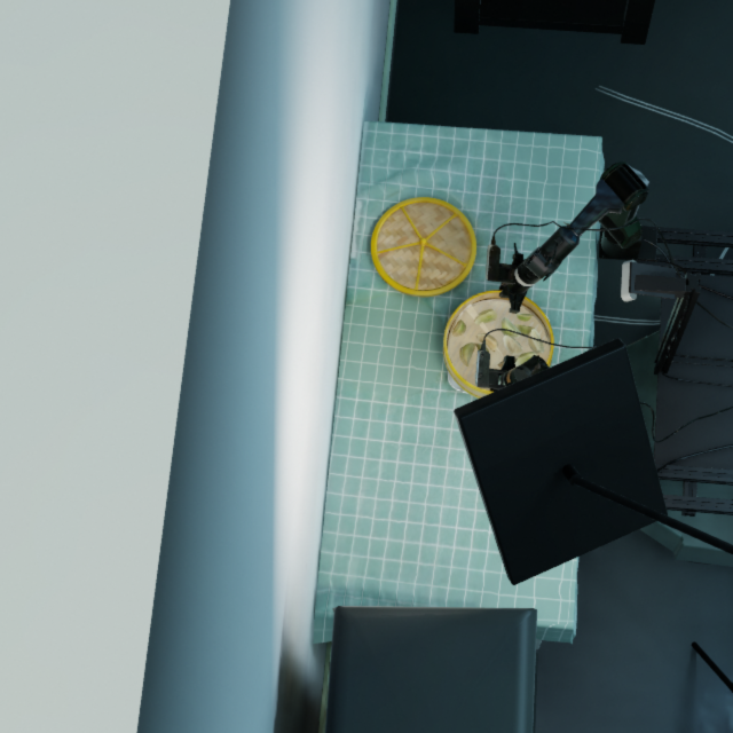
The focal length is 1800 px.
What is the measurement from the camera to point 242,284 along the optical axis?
2.572m

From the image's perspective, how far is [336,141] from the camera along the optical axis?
3.872 metres

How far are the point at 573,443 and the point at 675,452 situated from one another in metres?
1.065

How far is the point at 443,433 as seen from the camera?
168.96 inches

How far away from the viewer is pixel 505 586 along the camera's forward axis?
4.175 metres

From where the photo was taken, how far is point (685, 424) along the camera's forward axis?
13.696ft

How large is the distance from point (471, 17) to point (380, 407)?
1547 mm

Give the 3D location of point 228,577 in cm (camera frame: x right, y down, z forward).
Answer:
(-20.4, 31.3, 266.6)

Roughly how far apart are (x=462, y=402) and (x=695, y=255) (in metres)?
0.691

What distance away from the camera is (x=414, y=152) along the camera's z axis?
4511 mm

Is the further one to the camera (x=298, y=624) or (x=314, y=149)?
(x=298, y=624)

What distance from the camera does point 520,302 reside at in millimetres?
4200

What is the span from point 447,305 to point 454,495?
47.5cm

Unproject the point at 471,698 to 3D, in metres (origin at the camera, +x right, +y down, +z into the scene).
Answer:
(0.198, 0.627, 3.402)

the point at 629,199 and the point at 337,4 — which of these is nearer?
the point at 337,4

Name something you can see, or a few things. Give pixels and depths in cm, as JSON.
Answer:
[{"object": "bamboo steamer basket", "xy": [486, 297], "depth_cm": 430.3}, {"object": "round bamboo steamer lid", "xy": [420, 242], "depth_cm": 438.4}]

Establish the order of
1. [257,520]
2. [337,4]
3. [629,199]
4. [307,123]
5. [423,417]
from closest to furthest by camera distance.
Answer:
1. [257,520]
2. [307,123]
3. [337,4]
4. [629,199]
5. [423,417]

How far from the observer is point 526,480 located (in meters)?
3.279
